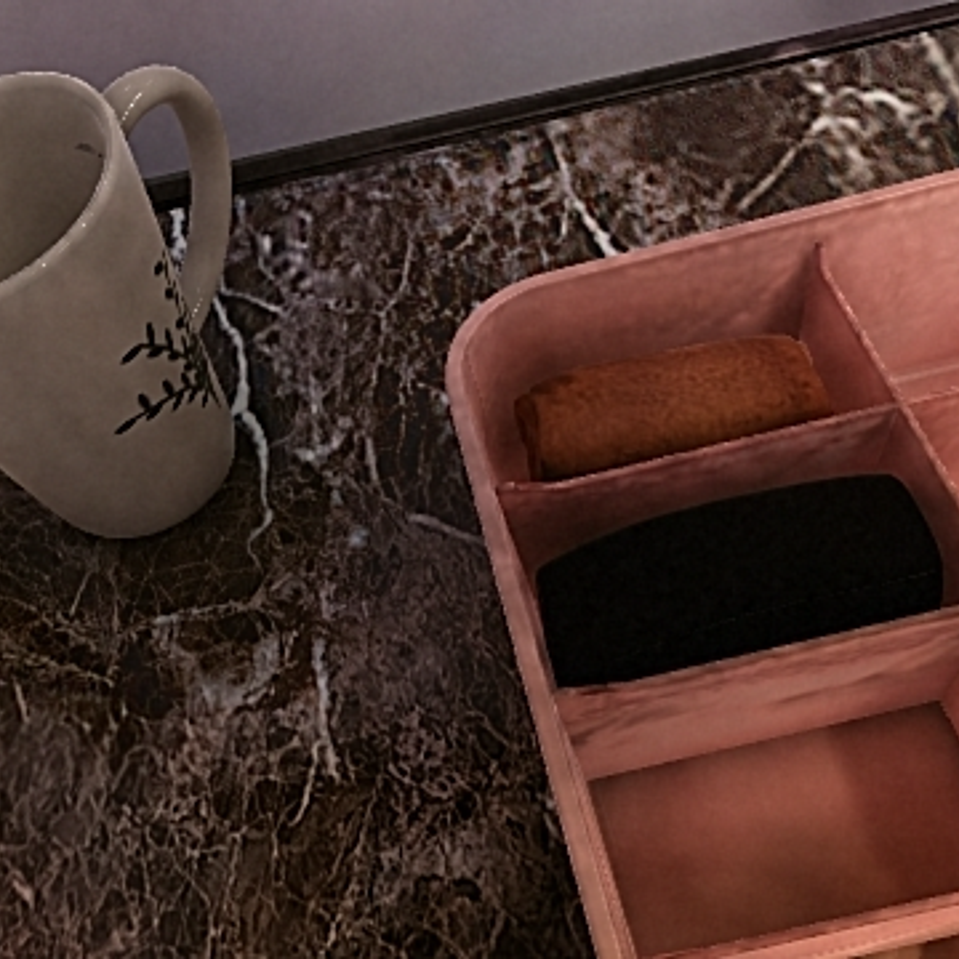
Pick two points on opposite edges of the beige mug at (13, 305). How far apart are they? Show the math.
True span ≈ 12.4 cm
Opposite edges: (11, 74), (16, 481)
Apparent span = √((16 - 11)² + (481 - 74)²) = 407 px
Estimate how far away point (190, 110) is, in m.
0.34
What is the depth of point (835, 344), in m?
0.31
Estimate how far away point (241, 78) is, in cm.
51.1
